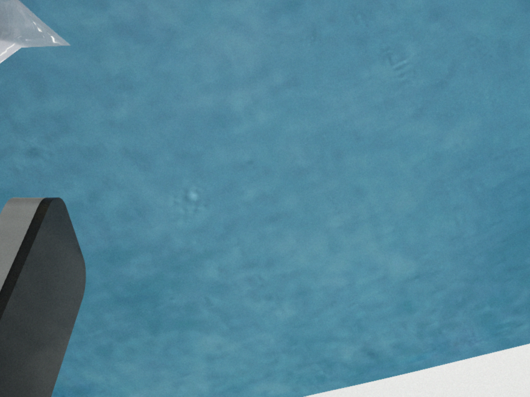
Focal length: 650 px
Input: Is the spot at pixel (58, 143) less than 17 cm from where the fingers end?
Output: no
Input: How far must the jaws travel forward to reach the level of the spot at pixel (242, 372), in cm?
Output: 20.7
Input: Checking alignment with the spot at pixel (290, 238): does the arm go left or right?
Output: left
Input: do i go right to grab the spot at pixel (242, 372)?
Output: no
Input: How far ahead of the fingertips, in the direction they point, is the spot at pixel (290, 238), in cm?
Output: 21.1
